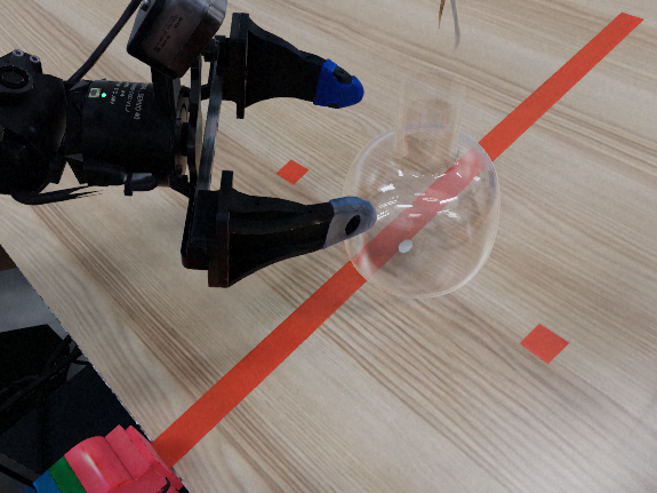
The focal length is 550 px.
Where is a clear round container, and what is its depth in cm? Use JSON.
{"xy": [430, 246], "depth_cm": 30.2}
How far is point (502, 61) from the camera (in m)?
0.485
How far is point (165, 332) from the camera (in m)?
0.374
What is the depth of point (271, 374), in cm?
34.3
